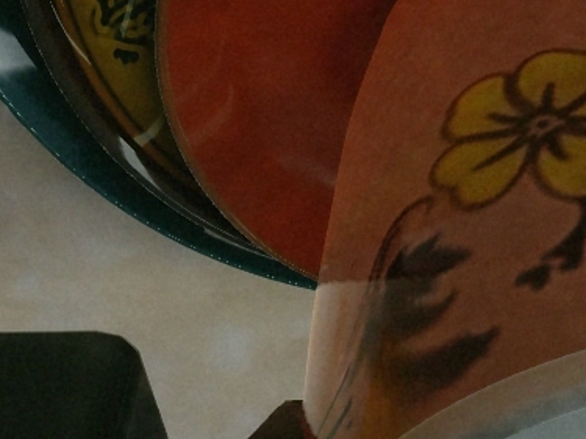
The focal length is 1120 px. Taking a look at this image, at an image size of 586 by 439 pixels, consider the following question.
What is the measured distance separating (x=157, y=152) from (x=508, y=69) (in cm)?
9.8

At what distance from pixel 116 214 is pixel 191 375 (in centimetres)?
5.6

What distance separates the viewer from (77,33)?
0.630ft

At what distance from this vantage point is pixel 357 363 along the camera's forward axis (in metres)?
0.109

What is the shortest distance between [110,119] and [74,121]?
0.040 feet

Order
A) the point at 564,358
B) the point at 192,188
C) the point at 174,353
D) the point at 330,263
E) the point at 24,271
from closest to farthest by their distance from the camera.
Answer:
the point at 564,358
the point at 330,263
the point at 192,188
the point at 24,271
the point at 174,353

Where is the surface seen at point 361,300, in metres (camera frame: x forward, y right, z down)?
(0.115, 0.007, 0.008)

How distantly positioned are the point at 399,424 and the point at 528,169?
28 millimetres

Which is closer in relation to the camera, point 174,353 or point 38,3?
point 38,3

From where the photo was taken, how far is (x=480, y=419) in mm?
90

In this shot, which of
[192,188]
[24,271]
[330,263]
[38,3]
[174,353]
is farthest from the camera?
[174,353]

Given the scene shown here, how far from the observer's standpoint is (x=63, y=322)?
277 millimetres

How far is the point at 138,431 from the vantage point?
3.1 centimetres

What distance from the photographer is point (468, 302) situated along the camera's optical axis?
0.100 m

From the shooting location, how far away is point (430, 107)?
0.129 metres

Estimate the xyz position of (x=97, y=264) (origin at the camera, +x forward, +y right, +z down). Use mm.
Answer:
(265, -46, 11)

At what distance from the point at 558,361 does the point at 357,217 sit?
0.139ft

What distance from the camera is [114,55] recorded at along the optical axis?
0.198 metres

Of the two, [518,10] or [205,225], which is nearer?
[518,10]

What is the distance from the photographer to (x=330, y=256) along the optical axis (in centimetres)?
13.3

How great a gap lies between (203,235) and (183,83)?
0.043 m

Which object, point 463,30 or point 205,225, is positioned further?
point 205,225

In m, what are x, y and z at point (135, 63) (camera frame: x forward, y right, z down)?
(0.201, -0.028, -0.028)
